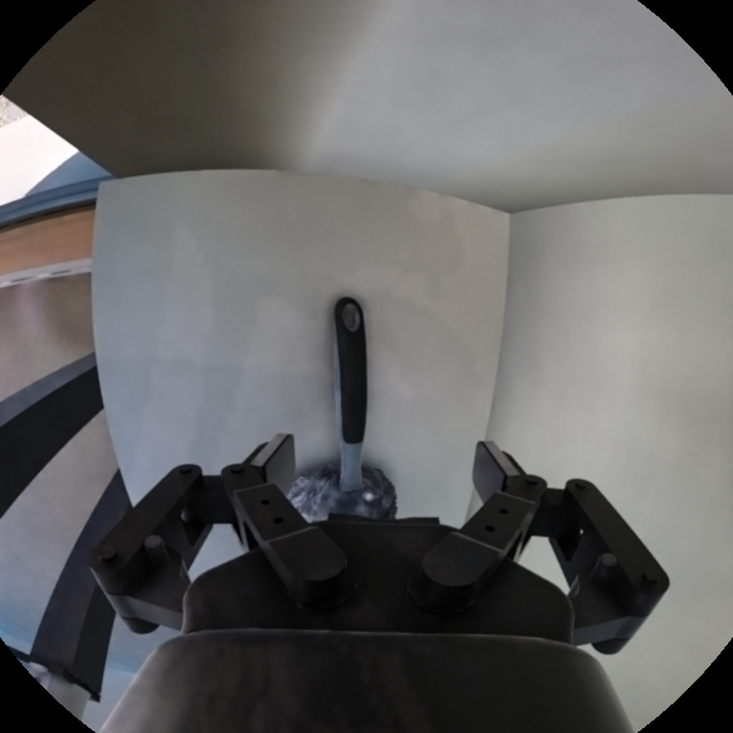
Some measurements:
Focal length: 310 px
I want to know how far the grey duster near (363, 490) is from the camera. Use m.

The grey duster near (363, 490) is at a depth of 0.267 meters.

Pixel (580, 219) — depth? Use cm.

Pixel (580, 219) has a depth from the camera of 20.5 centimeters.

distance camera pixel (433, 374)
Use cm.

The z-distance from the camera to pixel (433, 374) is 30.4 centimeters.

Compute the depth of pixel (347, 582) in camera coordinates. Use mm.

The camera is separated from pixel (347, 582) by 53 millimeters.

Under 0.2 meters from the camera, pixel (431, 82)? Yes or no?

yes

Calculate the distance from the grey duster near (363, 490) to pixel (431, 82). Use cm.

Measured in 3D, the distance from the grey duster near (363, 490) to pixel (431, 82) is 29.2 centimeters.

